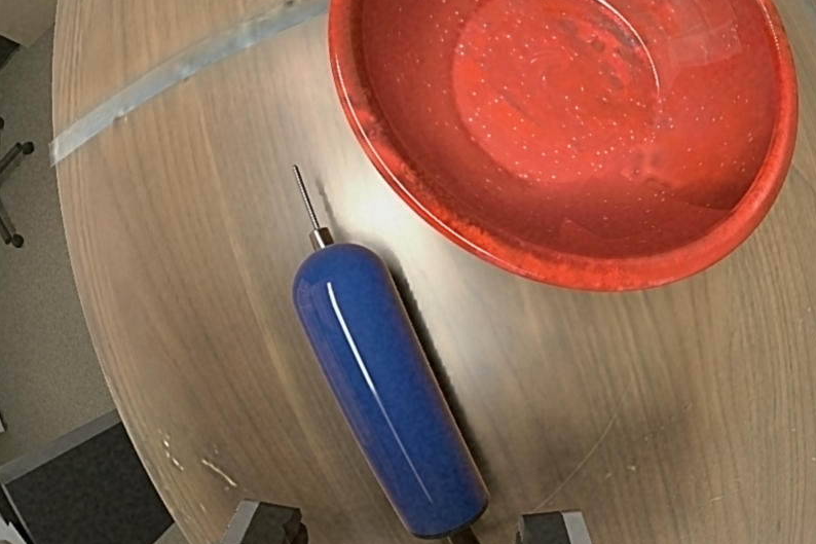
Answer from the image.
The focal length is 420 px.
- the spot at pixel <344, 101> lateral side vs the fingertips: left
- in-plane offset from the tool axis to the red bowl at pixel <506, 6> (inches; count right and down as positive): (+1, -6)
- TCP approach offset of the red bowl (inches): 4
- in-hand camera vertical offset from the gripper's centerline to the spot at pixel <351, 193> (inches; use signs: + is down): -3
